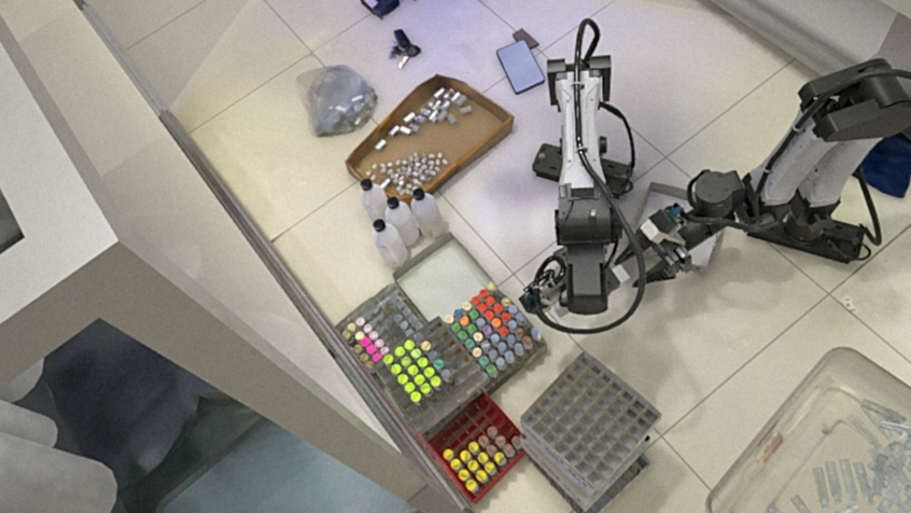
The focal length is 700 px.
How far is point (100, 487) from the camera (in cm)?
64.8
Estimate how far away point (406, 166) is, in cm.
153.4
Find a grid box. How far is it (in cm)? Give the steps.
Pixel: (593, 432)
Endpoints: (552, 382), (630, 453)
Size in the image = √((630 − 552)² + (453 − 382)²) = 105 px
Real size ≈ 14.9 cm
Depth = focal length × real size ÷ size in the image = 700 × 14.9 ÷ 105 = 99.3 cm
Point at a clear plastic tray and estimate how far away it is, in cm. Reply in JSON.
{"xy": [829, 434], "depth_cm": 114.2}
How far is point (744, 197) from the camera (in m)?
1.108
